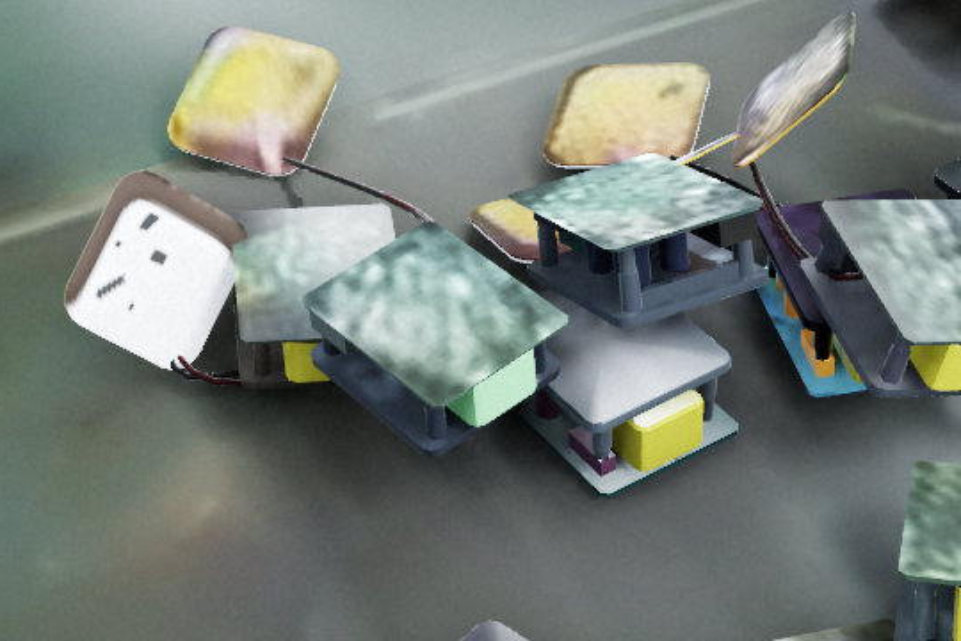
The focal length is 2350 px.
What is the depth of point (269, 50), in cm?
64.0
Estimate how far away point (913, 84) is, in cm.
63.1
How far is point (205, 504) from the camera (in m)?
0.52
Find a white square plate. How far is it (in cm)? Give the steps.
Position in the image: (182, 251)
Edge pixels: (212, 384), (237, 210)
Size in the image = √((237 − 212)² + (384 − 210)²) = 176 px
True size ≈ 4.4 cm
Distance from the camera = focal length × true size ÷ size in the image = 2350 × 4.4 ÷ 176 = 58.8 cm
